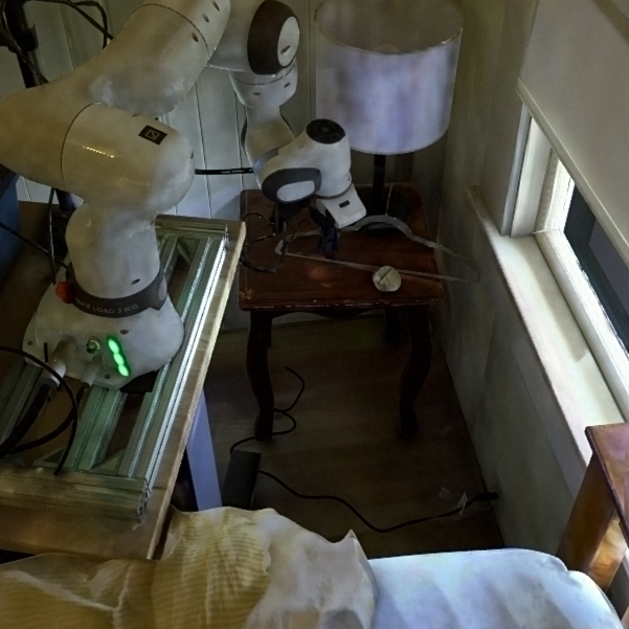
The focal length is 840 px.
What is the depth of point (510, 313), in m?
1.565
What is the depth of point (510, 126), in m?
1.450
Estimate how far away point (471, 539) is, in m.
1.860
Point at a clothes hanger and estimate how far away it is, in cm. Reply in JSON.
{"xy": [386, 216], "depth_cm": 183.2}
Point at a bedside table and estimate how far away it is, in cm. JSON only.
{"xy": [263, 291], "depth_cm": 172.6}
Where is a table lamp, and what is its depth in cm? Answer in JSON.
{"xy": [359, 27], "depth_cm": 170.4}
